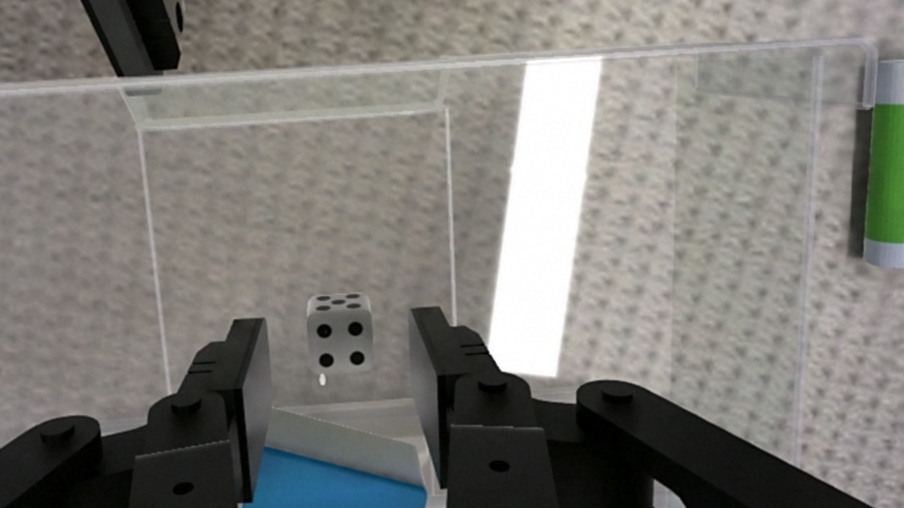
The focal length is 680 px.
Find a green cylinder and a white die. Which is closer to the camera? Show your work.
Green cylinder: pixel (887, 156), depth ~ 23.4 cm
White die: pixel (349, 327), depth ~ 16.1 cm
Comparison: 16.1 < 23.4
Closer: white die
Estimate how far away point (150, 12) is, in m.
0.134
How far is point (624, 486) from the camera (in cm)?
10.2
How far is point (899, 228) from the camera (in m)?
0.235
